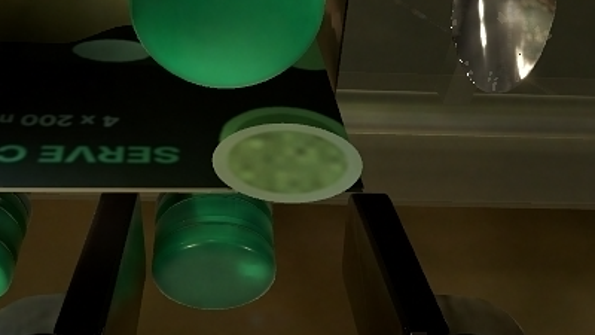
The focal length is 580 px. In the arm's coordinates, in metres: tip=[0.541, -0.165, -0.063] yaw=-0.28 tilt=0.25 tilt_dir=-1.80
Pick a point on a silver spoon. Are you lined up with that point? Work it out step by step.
Silver spoon: pixel (497, 5)
Spot straight below the gripper: (243, 195)
Offset right in the picture ≈ 0.117 m
Offset up in the picture ≈ -0.041 m, ignoring height (the point only appears above the landing spot because of the viewpoint)
Picture right, in the arm's axes = (cos(yaw), sin(yaw)) = (cos(-0.28), sin(-0.28)) = (0.961, -0.276)
Picture up, in the arm's axes = (-sin(yaw), cos(yaw)) = (0.276, 0.961)
Move = offset right × picture right + offset up × picture up = 0.117 × (0.961, -0.276) + (-0.041) × (0.276, 0.961) = (0.101, -0.072) m
New position = tip + move = (0.541, -0.165) + (0.101, -0.072) = (0.642, -0.237) m
Distance to move = √(0.101² + (-0.072)²) = 0.124 m
Lined up (within 0.02 m)? 0.124 ≥ 0.02, so no
